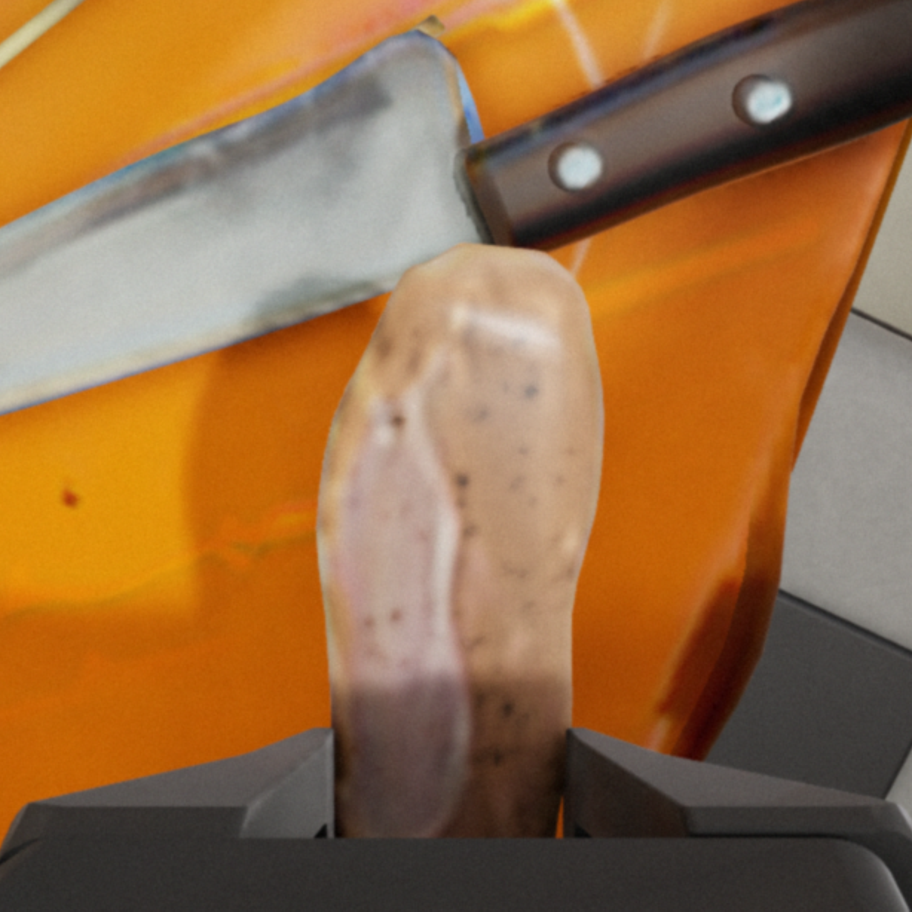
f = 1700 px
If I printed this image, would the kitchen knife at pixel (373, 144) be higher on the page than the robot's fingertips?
Yes.
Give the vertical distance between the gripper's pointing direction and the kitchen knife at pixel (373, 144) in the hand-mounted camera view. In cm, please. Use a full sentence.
Relative to where the jaws point in the wrist view, the kitchen knife is 6.8 cm up.
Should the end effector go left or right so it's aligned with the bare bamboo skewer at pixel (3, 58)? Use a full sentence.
To bring the tool in line with the bare bamboo skewer at pixel (3, 58), nudge it left.
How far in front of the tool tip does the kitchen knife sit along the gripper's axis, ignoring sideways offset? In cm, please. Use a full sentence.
Along where the gripper points, the separation between its tips and the kitchen knife is 8.4 cm.
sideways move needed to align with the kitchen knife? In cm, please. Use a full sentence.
To line the gripper up with the kitchen knife, it needs to move 1.1 cm left.
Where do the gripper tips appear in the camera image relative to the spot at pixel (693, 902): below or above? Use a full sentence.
The gripper tips appear above the spot at pixel (693, 902) in the camera image.
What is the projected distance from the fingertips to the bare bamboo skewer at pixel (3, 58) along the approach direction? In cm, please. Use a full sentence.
Counting only the direction the gripper points, the bare bamboo skewer at pixel (3, 58) is ahead of the jaw tips by 8.9 cm.
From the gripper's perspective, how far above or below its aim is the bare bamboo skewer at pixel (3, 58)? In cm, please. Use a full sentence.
According to the wrist camera, the bare bamboo skewer at pixel (3, 58) sits relative to the claw's center line at 8.2 cm up.
